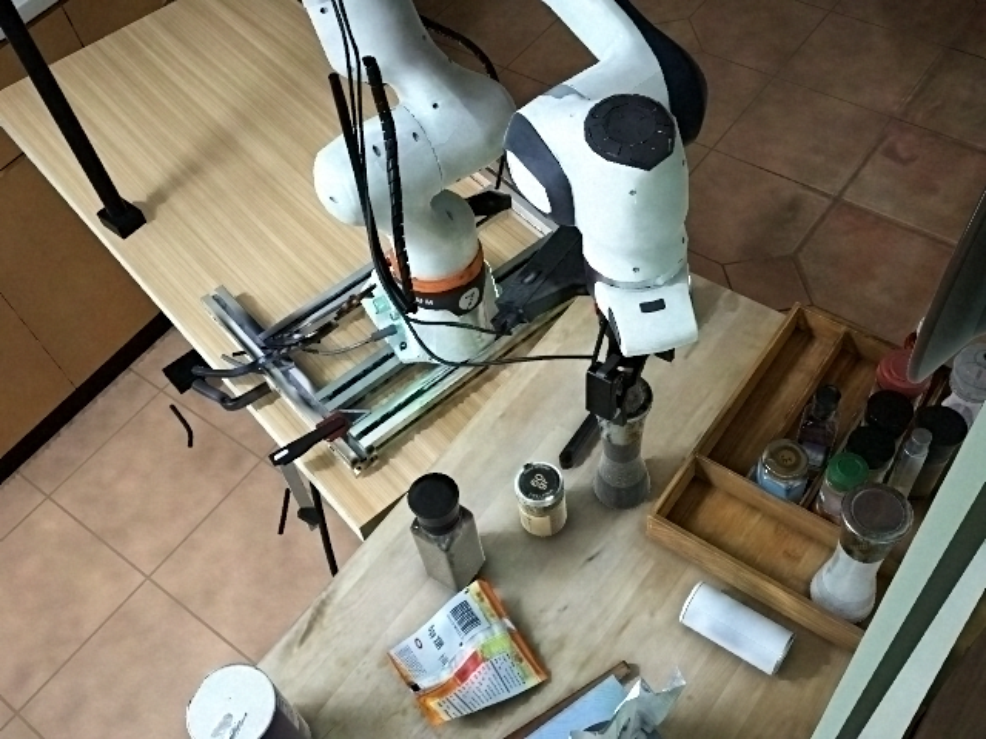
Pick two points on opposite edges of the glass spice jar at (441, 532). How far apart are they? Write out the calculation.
True size: about 6.9 cm
Opposite edges: (415, 543), (474, 521)
Size in the image = sqrt((474 - 415)^2 + (543 - 521)^2) = 63 px
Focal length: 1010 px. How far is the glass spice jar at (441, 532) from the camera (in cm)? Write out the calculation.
Distance = focal length * true size / size in the image = 1010 * 6.9 / 63 = 110.6 cm
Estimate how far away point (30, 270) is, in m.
2.178
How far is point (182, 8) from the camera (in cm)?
200.8
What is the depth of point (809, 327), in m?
1.279
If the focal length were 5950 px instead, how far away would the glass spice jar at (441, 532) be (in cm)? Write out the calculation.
Distance = focal length * true size / size in the image = 5950 * 6.9 / 63 = 651.7 cm
